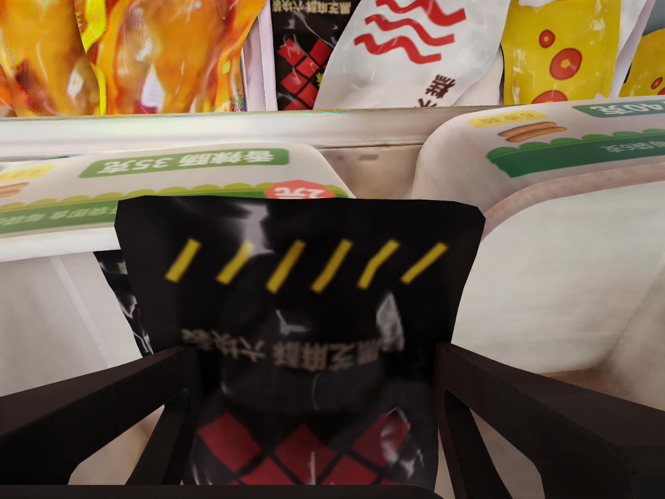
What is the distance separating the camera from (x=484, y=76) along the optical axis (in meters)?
0.332

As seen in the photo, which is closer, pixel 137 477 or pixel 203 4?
pixel 137 477

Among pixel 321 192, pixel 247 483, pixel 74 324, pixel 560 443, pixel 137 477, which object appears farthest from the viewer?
pixel 74 324

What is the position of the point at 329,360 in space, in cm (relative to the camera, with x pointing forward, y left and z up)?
(11.3, 0.1, -2.8)

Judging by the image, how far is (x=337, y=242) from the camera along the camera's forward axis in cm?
10.3

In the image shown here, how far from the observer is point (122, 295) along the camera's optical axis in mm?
230

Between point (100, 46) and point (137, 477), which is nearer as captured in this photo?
point (137, 477)

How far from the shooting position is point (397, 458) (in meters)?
0.131

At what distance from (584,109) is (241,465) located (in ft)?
0.670

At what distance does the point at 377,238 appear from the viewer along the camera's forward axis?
10.5cm

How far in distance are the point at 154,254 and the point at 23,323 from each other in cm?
18.6

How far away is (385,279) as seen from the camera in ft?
0.363

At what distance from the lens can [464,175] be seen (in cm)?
17.3

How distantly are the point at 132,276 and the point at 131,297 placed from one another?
5.54 inches

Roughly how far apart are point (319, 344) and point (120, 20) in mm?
290

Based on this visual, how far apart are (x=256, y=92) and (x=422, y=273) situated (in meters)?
0.277

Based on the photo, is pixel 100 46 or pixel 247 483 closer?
pixel 247 483

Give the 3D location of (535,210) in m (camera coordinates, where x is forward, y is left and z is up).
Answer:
(0.266, -0.120, 0.023)

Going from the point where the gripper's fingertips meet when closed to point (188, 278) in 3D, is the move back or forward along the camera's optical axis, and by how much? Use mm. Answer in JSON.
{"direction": "back", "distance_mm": 20}

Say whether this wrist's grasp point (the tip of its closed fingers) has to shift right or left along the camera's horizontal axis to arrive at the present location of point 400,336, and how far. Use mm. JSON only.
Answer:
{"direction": "right", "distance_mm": 22}

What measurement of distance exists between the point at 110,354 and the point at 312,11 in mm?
271

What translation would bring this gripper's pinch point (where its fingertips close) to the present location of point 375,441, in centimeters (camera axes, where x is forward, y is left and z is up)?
(0.0, -1.6, -2.2)

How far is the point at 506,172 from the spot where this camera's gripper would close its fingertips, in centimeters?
9.2

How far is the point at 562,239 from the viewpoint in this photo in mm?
283

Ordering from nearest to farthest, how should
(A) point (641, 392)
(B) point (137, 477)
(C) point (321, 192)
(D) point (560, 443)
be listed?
(D) point (560, 443) < (B) point (137, 477) < (C) point (321, 192) < (A) point (641, 392)

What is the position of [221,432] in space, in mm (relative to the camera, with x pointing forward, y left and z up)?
(126, 31, -51)

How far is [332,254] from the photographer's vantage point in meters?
0.104
